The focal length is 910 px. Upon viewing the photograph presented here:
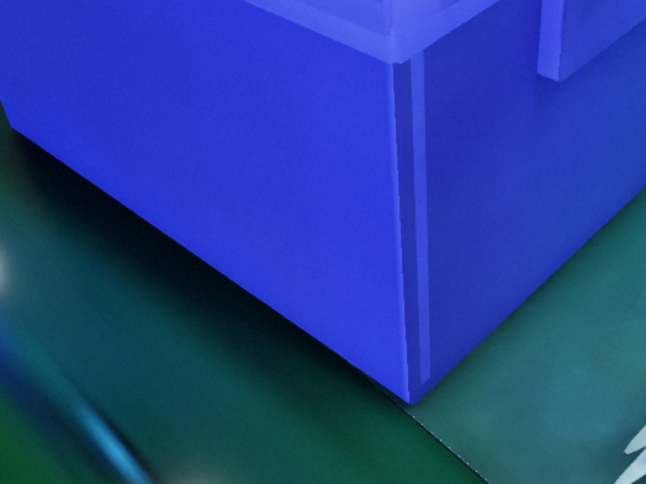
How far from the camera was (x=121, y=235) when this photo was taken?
16.0 centimetres

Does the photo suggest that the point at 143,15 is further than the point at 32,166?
No

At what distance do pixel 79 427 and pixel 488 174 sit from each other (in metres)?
0.067

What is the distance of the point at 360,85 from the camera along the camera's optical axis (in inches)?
3.73

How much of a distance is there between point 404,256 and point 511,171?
2.0 cm

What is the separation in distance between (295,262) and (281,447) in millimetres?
25

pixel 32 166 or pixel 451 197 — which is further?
pixel 32 166

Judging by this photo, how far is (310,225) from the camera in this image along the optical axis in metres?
0.119

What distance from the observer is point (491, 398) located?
0.415 feet

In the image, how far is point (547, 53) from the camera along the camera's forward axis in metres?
0.107

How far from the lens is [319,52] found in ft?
0.317

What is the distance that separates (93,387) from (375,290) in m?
0.047

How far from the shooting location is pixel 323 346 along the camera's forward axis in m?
0.136

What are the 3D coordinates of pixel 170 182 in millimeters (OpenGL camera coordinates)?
(-24, 9, -144)

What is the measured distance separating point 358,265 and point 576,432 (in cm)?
3.8

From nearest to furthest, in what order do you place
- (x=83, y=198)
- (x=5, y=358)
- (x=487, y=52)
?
(x=487, y=52)
(x=5, y=358)
(x=83, y=198)

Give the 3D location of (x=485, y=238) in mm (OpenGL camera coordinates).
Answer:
(21, 0, -119)

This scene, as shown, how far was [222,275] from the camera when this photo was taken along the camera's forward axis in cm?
15.0

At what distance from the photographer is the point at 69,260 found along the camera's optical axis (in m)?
0.156

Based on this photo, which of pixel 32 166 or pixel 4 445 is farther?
pixel 32 166

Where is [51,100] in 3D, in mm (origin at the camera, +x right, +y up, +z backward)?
(-48, 25, -162)

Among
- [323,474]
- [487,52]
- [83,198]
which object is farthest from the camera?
[83,198]

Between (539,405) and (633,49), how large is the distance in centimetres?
5.2
